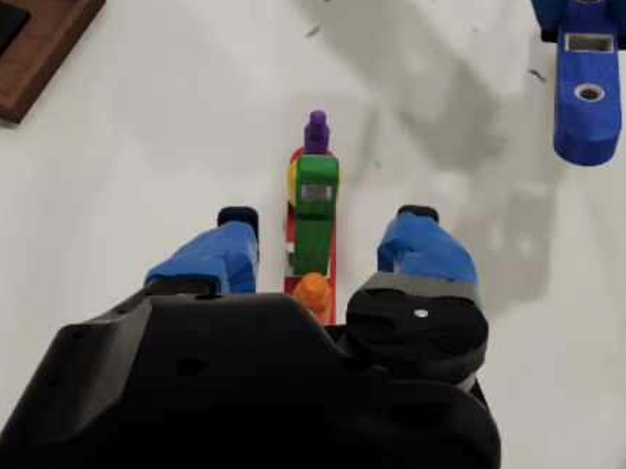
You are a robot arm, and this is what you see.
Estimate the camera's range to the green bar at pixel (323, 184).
It's about 27.2 cm away.
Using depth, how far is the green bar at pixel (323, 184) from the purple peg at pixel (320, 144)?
4.5 cm
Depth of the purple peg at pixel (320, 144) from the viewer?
It's 31.2 cm away.
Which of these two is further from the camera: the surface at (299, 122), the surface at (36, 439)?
The surface at (299, 122) is further away.
